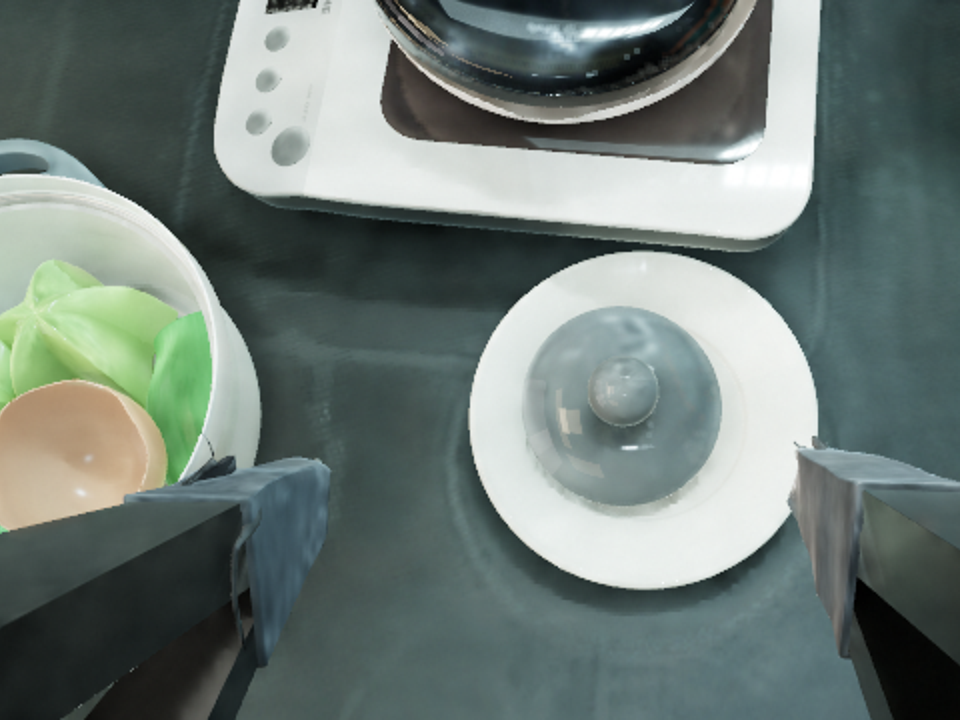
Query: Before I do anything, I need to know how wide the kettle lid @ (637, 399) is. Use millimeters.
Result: roughly 57 millimeters
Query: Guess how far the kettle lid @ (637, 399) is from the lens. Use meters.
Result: Depth: 0.285 meters.
